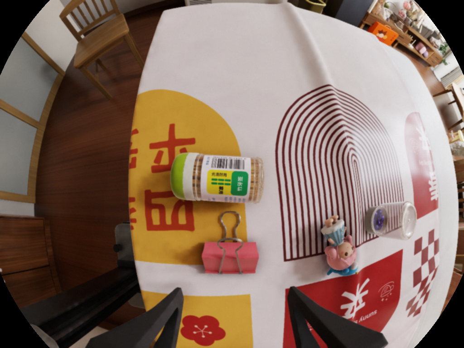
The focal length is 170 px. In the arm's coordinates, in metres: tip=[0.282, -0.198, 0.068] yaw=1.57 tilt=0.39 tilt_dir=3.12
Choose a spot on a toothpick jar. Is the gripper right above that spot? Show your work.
Toothpick jar: pixel (231, 184)
Going straight down, the gripper lands at: (234, 270)
Gap right in the picture ≈ -0.003 m
Gap up in the picture ≈ 0.081 m
Picture right, in the arm's axes = (cos(yaw), sin(yaw)) = (cos(1.57), sin(1.57)) = (0.001, 1.000)
Picture up, in the arm's axes = (-sin(yaw), cos(yaw)) = (-1.000, 0.001)
Move = gap right × picture right + gap up × picture up = -0.003 × (0.001, 1.000) + 0.081 × (-1.000, 0.001) = (-0.081, -0.003) m
Target = tip + move = (0.282, -0.198) + (-0.081, -0.003) = (0.201, -0.201) m
Length of the move = √((-0.081)² + (-0.003)²) = 0.081 m
Lined up (within 0.02 m)? 0.081 ≥ 0.02, so no
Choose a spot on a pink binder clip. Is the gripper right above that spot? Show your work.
Pink binder clip: pixel (239, 258)
Going straight down, the gripper lands at: (234, 270)
Gap right in the picture ≈ 0.004 m
Gap up in the picture ≈ 0.018 m
Picture right, in the arm's axes = (cos(yaw), sin(yaw)) = (cos(1.57), sin(1.57)) = (0.001, 1.000)
Picture up, in the arm's axes = (-sin(yaw), cos(yaw)) = (-1.000, 0.001)
Move = gap right × picture right + gap up × picture up = 0.004 × (0.001, 1.000) + 0.018 × (-1.000, 0.001) = (-0.018, 0.004) m
Target = tip + move = (0.282, -0.198) + (-0.018, 0.004) = (0.264, -0.194) m
Length of the move = √((-0.018)² + 0.004²) = 0.018 m
Lined up (within 0.02 m)? 0.018 < 0.02, so yes
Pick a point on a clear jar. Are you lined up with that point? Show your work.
Clear jar: pixel (386, 218)
Going straight down, the gripper lands at: (234, 270)
Gap right in the picture ≈ 0.159 m
Gap up in the picture ≈ 0.042 m
Picture right, in the arm's axes = (cos(yaw), sin(yaw)) = (cos(1.57), sin(1.57)) = (0.001, 1.000)
Picture up, in the arm's axes = (-sin(yaw), cos(yaw)) = (-1.000, 0.001)
Move = gap right × picture right + gap up × picture up = 0.159 × (0.001, 1.000) + 0.042 × (-1.000, 0.001) = (-0.042, 0.159) m
Target = tip + move = (0.282, -0.198) + (-0.042, 0.159) = (0.240, -0.039) m
Length of the move = √((-0.042)² + 0.159²) = 0.164 m
Lined up (within 0.02 m)? 0.164 ≥ 0.02, so no
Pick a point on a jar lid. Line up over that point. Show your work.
Jar lid: pixel (185, 176)
Going straight down, the gripper lands at: (234, 270)
Gap right in the picture ≈ -0.039 m
Gap up in the picture ≈ 0.087 m
Picture right, in the arm's axes = (cos(yaw), sin(yaw)) = (cos(1.57), sin(1.57)) = (0.001, 1.000)
Picture up, in the arm's axes = (-sin(yaw), cos(yaw)) = (-1.000, 0.001)
Move = gap right × picture right + gap up × picture up = -0.039 × (0.001, 1.000) + 0.087 × (-1.000, 0.001) = (-0.087, -0.039) m
Target = tip + move = (0.282, -0.198) + (-0.087, -0.039) = (0.195, -0.237) m
Length of the move = √((-0.087)² + (-0.039)²) = 0.095 m
Lined up before the move (within 0.02 m)? 0.095 ≥ 0.02, so no
